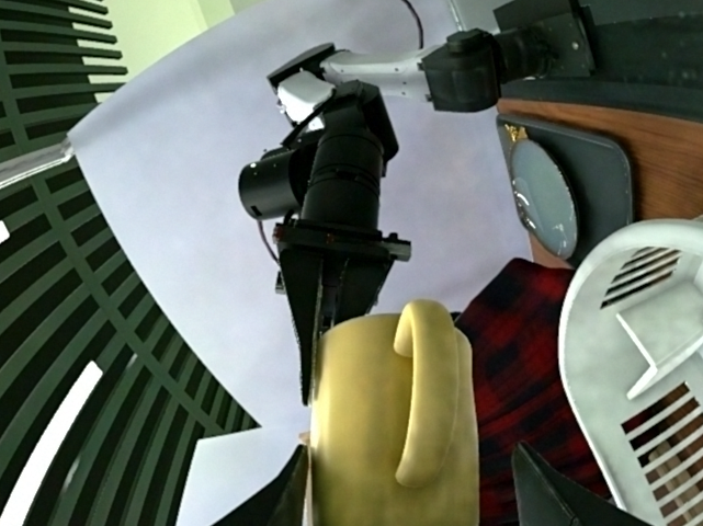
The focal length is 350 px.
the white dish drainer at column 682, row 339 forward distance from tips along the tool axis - 10.5 cm
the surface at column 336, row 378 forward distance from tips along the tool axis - 1.0 cm
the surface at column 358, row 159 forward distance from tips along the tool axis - 12.2 cm
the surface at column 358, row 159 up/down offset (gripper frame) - up 16.7 cm
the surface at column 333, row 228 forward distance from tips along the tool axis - 6.2 cm
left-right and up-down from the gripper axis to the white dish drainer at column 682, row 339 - right 26.1 cm, then up 1.5 cm
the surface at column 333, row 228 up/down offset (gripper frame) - up 11.2 cm
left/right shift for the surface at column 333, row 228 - left 4.1 cm
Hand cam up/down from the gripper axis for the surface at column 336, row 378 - up
